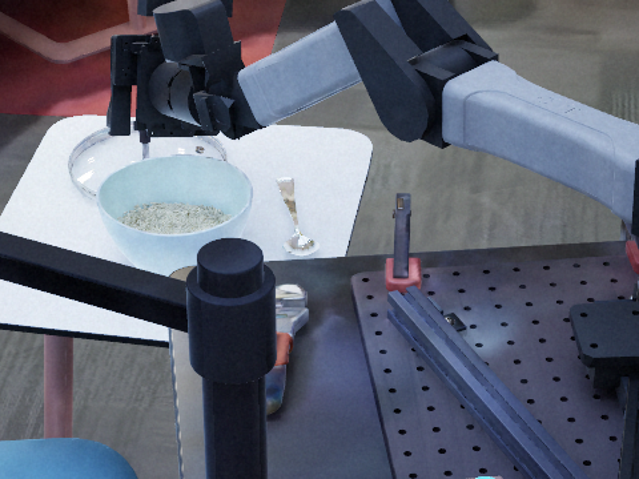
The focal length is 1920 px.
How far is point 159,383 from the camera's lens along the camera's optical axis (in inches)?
107.83

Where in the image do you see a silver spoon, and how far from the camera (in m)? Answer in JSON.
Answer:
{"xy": [302, 245], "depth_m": 1.899}

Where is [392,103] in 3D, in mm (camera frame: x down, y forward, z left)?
(-111, 1559, -59)

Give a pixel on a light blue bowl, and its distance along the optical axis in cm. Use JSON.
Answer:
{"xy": [217, 189], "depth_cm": 190.2}

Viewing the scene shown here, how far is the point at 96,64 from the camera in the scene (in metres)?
3.564

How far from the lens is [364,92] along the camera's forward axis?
346.7 centimetres

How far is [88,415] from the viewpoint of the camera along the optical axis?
267.7 centimetres

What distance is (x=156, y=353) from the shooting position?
280.1 centimetres

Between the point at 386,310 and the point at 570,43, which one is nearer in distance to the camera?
the point at 386,310

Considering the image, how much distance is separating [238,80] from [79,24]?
2.035m

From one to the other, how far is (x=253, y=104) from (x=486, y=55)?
0.842 feet

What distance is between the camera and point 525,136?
1.489 metres

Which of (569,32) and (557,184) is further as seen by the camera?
(569,32)

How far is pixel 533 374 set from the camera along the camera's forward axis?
1476mm

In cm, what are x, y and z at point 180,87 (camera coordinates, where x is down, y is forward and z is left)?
(-14.5, 182.0, 13.2)

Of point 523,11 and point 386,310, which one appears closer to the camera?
point 386,310

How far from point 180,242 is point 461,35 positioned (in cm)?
36.2

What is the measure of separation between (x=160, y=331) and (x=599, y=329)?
0.487 meters

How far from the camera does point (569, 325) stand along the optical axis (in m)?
1.531
